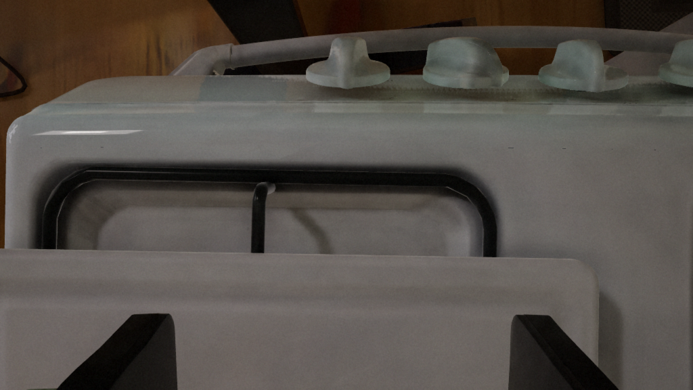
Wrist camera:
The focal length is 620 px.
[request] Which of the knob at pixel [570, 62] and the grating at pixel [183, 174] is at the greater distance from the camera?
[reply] the knob
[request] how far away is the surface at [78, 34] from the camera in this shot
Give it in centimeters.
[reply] 126.2 cm
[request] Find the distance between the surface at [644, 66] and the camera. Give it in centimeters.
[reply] 98.4 cm
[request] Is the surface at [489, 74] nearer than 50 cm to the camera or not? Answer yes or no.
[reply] yes
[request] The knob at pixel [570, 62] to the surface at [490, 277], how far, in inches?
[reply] 6.5 in
